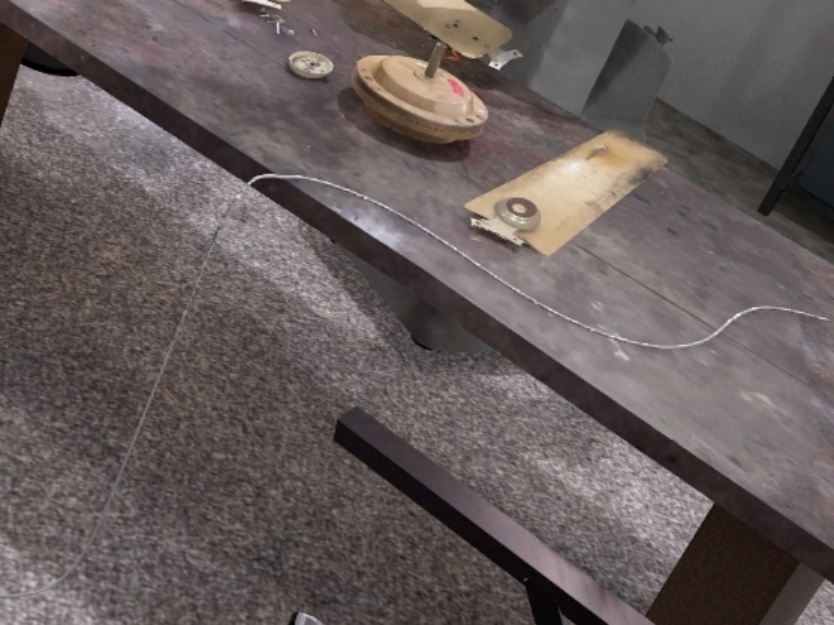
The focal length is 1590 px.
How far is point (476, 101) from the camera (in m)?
2.236
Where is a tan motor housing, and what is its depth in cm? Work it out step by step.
Location: (458, 113)
Opposite edges: (365, 106), (468, 88)
Size in pixels = √((468 − 365)² + (106 − 88)²) = 105 px
Physical size ≈ 15.1 cm
Distance = focal length × physical size / size in pixels = 1590 × 15.1 / 105 = 228.7 cm
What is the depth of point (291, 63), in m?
2.240
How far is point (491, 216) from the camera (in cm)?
204.6
